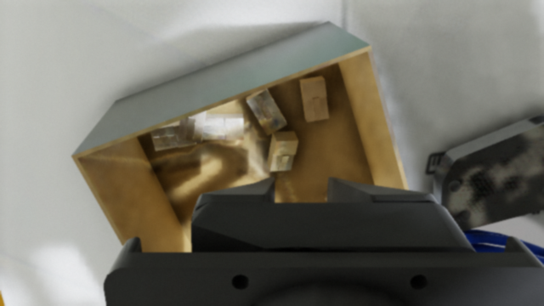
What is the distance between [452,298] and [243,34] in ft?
0.543

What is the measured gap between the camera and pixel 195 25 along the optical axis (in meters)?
0.230

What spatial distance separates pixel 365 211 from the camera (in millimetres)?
127

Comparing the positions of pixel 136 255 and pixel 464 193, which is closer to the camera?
pixel 136 255

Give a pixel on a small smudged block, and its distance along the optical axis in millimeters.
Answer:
[266,114], 236 millimeters

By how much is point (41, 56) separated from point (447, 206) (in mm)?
227

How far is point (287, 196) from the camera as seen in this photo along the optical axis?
26.6cm

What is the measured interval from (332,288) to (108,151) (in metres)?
0.131

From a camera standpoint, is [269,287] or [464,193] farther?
[464,193]

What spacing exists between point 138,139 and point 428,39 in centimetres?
15.9

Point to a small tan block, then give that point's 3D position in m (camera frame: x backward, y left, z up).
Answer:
[285, 144], at (-0.238, -0.007, 0.004)

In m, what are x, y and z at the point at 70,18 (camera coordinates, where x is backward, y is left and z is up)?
(-0.224, 0.096, 0.064)

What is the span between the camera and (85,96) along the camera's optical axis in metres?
0.237

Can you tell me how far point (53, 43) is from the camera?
227 mm

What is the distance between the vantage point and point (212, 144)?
9.86 inches

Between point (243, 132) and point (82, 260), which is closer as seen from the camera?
point (243, 132)

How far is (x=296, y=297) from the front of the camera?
0.102 m

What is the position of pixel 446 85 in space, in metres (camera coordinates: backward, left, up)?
(-0.251, -0.093, 0.036)

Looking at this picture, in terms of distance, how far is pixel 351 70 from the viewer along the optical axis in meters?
0.208
